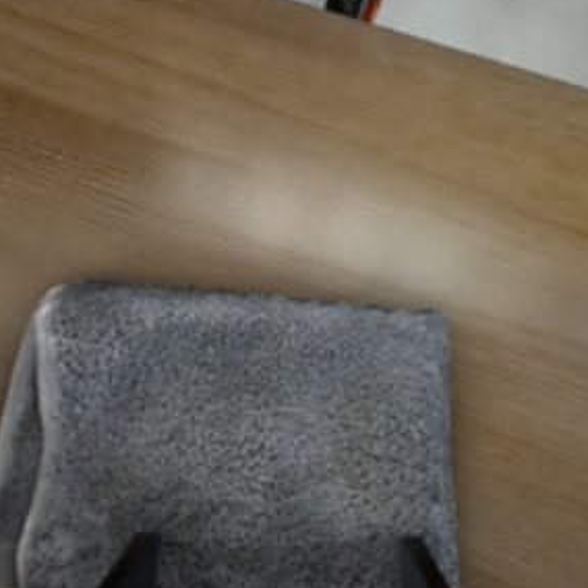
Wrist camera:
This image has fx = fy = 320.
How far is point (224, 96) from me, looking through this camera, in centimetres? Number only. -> 16.7
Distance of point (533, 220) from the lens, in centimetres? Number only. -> 16.3
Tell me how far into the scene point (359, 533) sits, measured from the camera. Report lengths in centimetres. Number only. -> 13.3
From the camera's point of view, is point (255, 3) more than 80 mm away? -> yes
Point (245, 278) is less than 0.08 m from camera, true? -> no
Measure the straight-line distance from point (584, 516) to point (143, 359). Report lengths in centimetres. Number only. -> 20.6
